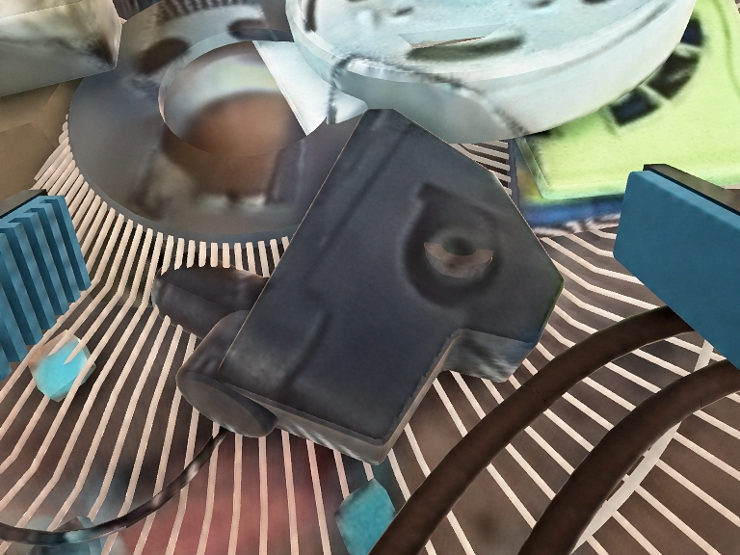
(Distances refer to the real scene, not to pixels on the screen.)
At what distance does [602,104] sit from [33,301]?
0.408 ft

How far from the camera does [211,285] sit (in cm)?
11.1

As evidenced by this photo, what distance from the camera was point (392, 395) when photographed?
0.09 meters

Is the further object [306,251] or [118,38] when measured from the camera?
[118,38]

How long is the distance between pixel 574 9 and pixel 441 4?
3.3 centimetres

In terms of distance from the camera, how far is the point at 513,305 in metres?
0.10

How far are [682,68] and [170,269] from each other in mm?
144

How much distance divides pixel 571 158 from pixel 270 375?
89mm

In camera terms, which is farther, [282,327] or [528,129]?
[528,129]

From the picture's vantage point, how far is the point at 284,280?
10.3 centimetres

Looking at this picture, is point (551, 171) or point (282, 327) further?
point (551, 171)

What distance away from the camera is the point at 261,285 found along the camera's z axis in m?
0.11

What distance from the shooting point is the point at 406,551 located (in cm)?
6.4

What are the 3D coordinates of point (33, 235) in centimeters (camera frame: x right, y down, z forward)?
(-4.8, -0.6, 7.4)

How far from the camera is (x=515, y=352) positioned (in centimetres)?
10.1

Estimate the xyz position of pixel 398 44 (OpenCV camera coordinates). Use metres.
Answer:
(0.007, -0.058, 0.129)

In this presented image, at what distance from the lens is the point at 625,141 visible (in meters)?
0.13
